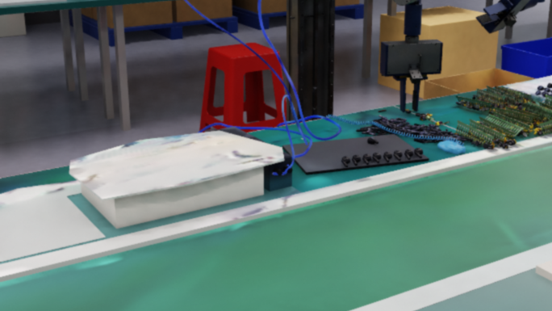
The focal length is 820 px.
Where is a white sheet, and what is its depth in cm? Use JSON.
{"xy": [189, 166], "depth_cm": 159.2}
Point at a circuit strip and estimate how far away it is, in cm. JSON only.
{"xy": [468, 139], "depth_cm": 196.0}
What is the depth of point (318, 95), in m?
2.760
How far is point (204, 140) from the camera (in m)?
1.740
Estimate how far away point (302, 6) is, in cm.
258.0
